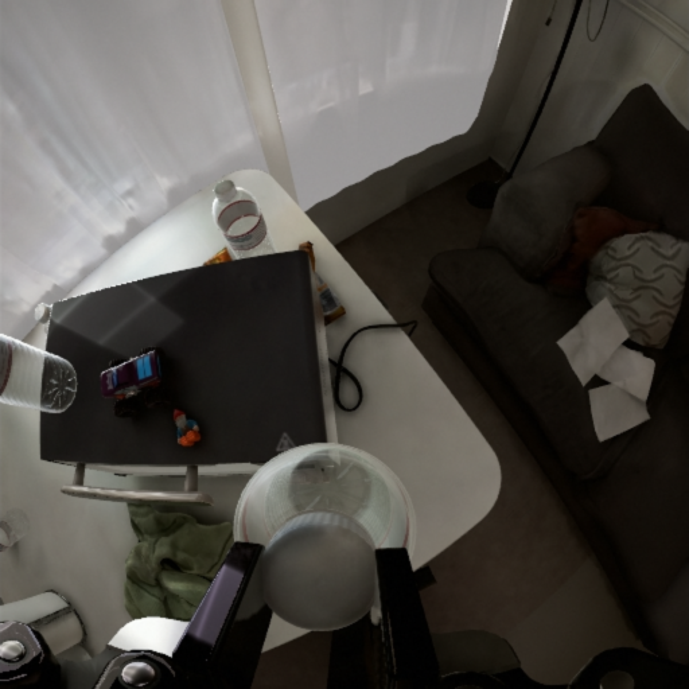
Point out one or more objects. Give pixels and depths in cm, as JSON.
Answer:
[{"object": "water bottle", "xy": [43, 373], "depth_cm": 23.9}, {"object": "small toy", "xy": [191, 427], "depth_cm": 27.4}, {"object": "black power cord", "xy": [337, 393], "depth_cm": 47.8}]

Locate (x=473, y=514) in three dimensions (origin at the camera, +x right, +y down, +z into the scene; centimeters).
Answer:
(19.1, 25.4, 43.5)

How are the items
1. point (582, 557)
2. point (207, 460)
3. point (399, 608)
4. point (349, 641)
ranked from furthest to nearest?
point (582, 557) > point (349, 641) > point (207, 460) > point (399, 608)

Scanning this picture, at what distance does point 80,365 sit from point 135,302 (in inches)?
3.98

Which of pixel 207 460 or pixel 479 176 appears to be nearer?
pixel 207 460

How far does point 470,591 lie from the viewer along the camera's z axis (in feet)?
3.295

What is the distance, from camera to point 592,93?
801mm

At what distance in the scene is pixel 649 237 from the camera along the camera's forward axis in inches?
26.39

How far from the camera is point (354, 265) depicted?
1379mm

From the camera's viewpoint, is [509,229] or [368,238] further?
[368,238]

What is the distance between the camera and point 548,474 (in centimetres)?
101.5

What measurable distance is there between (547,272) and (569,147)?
0.817 metres

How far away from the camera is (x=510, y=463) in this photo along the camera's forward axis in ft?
3.749

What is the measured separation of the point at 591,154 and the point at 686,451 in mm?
1080

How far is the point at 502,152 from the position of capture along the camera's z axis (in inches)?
56.96

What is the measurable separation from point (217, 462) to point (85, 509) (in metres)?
0.444

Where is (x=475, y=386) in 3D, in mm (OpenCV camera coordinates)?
(505, 163, 1230)

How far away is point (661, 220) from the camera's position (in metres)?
0.689
